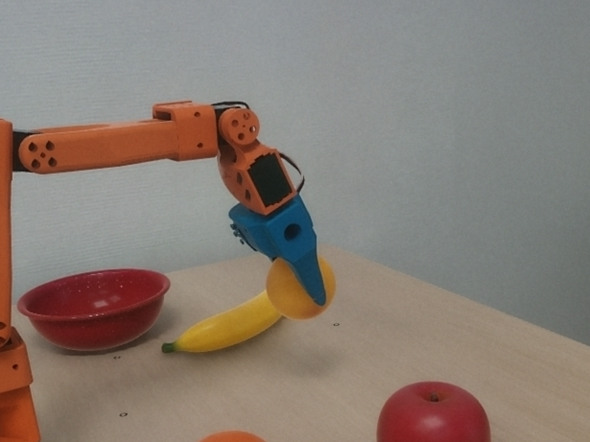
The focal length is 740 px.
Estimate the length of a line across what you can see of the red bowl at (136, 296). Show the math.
True size ≈ 13.9 cm
Edge pixels: (29, 320), (163, 301)
Size in the image = √((163 - 29)² + (320 - 301)²) = 135 px
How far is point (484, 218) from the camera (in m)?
1.351
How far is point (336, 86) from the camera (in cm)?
113.5
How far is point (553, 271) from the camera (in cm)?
147.5
